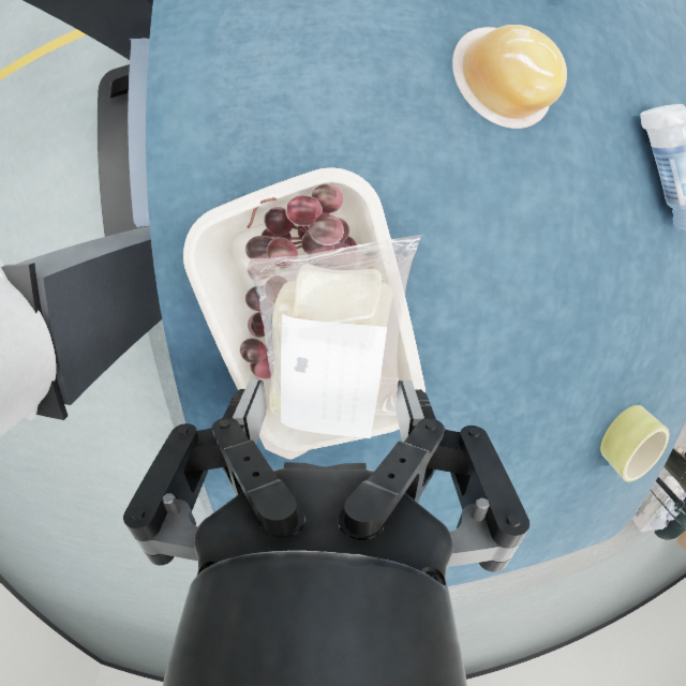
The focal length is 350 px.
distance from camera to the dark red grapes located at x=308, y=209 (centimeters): 17.3
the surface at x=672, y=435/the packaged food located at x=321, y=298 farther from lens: surface at x=672, y=435
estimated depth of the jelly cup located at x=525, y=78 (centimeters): 16.6
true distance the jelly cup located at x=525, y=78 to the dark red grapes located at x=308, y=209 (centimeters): 17.4
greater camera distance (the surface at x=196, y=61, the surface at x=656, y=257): surface at x=656, y=257
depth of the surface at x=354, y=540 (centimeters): 9.6
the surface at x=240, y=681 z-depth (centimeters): 3.9
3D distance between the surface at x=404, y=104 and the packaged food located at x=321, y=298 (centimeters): 16.7
